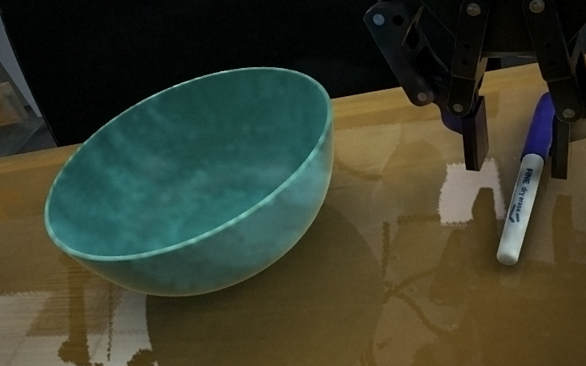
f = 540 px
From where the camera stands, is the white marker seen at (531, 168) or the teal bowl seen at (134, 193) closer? white marker
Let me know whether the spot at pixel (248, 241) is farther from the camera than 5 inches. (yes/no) yes
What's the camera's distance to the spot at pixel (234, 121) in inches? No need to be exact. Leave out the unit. 15
